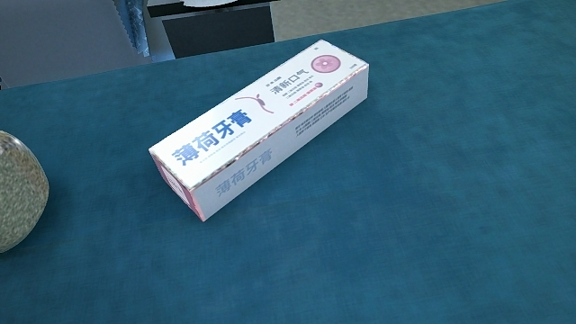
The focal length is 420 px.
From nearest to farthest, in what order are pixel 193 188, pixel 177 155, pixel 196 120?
1. pixel 193 188
2. pixel 177 155
3. pixel 196 120

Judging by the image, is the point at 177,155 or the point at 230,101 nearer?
the point at 177,155

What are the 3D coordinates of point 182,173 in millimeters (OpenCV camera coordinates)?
(-78, 8, 309)

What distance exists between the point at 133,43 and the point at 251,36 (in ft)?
0.761

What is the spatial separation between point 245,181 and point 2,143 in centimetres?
17.8

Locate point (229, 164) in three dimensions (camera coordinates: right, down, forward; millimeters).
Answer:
(-43, 2, 312)

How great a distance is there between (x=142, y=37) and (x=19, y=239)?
458 millimetres

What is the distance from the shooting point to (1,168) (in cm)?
29.9

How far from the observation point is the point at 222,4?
539 millimetres

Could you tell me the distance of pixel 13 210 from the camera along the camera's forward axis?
31.0cm

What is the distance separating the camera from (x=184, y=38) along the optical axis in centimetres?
56.0

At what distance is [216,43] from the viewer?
0.570m

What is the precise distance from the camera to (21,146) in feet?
1.049

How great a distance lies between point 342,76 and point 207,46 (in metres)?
0.275

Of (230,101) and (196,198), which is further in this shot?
(230,101)

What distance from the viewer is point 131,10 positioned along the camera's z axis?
0.686 metres

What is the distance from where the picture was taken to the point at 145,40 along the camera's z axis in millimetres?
692
